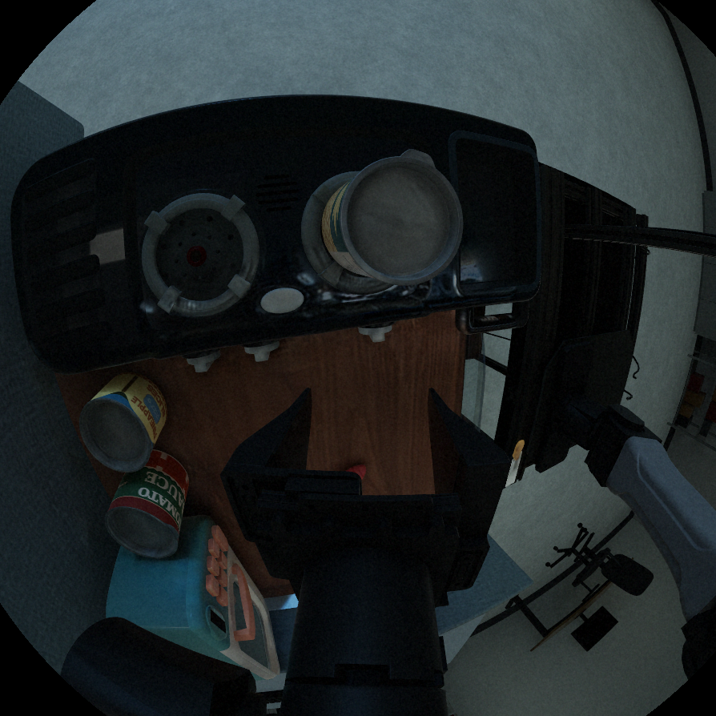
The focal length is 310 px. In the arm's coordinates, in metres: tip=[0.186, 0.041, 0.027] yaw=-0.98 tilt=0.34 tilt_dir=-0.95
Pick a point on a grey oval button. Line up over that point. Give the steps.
Grey oval button: pixel (280, 304)
Going straight down, the gripper lands at: (339, 356)
Offset right in the picture ≈ -0.048 m
Offset up in the picture ≈ 0.056 m
Picture right, in the arm's axes = (cos(yaw), sin(yaw)) = (cos(-0.98), sin(-0.98)) = (0.557, -0.830)
Picture up, in the arm's axes = (-sin(yaw), cos(yaw)) = (0.830, 0.557)
Move = offset right × picture right + offset up × picture up = -0.048 × (0.557, -0.830) + 0.056 × (0.830, 0.557) = (0.020, 0.071) m
Goal = tip + move = (0.186, 0.041) + (0.020, 0.071) = (0.206, 0.112) m
Distance to move = √(0.020² + 0.071²) = 0.074 m
Lined up before the move (within 0.02 m)? 0.074 ≥ 0.02, so no
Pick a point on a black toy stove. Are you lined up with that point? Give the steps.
Black toy stove: pixel (219, 218)
Going straight down, the gripper lands at: (339, 356)
Offset right in the picture ≈ -0.086 m
Offset up in the picture ≈ 0.116 m
Picture right, in the arm's axes = (cos(yaw), sin(yaw)) = (cos(-0.98), sin(-0.98)) = (0.557, -0.830)
Picture up, in the arm's axes = (-sin(yaw), cos(yaw)) = (0.830, 0.557)
Move = offset right × picture right + offset up × picture up = -0.086 × (0.557, -0.830) + 0.116 × (0.830, 0.557) = (0.048, 0.136) m
Goal = tip + move = (0.186, 0.041) + (0.048, 0.136) = (0.234, 0.177) m
Distance to move = √(0.048² + 0.136²) = 0.144 m
Lined up (within 0.02 m)? 0.144 ≥ 0.02, so no
